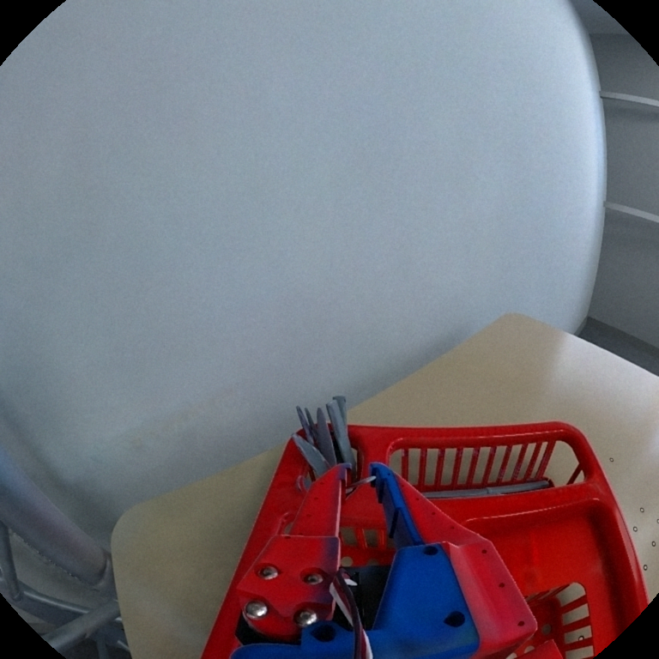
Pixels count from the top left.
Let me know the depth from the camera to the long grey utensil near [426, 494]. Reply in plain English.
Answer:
22.2 centimetres, roughly.
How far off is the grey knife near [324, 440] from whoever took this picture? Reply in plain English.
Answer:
Depth: 21.8 centimetres.
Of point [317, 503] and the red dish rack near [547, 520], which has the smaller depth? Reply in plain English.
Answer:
Pretty sure it's point [317, 503].
